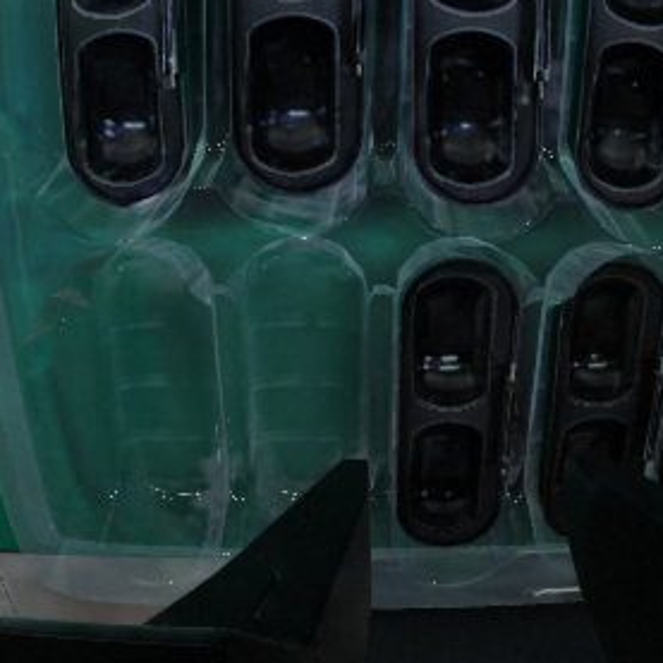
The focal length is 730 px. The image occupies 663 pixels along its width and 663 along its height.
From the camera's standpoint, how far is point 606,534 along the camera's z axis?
8.7 centimetres

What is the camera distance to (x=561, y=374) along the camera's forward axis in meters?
0.141

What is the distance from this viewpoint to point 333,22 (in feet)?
0.383

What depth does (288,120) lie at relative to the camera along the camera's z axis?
0.424 feet

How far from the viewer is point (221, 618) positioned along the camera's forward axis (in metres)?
0.059

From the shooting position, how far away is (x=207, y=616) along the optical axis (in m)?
0.059

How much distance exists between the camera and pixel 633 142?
128 millimetres

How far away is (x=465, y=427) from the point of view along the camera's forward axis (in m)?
0.150

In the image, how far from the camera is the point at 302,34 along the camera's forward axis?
122mm
